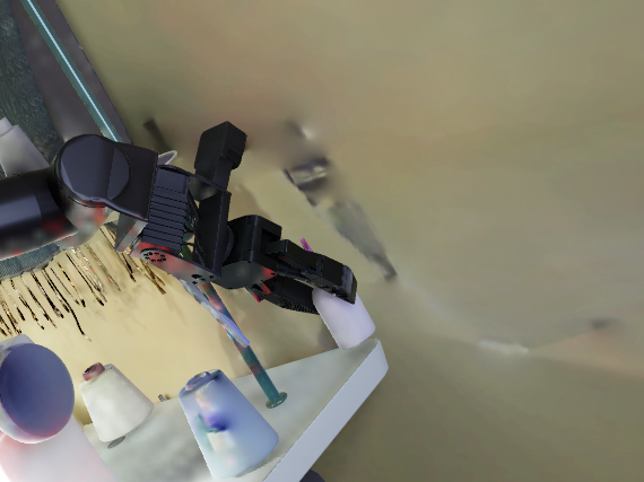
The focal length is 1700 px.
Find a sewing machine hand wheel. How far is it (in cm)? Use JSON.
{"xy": [29, 412], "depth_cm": 169.5}
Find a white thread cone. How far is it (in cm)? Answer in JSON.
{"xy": [107, 397], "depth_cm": 208.5}
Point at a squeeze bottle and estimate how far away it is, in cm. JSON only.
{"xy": [342, 317], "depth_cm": 185.7}
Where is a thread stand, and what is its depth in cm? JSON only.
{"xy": [215, 308], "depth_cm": 185.2}
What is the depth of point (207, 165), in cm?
178.5
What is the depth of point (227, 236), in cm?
175.4
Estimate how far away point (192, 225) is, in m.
1.733
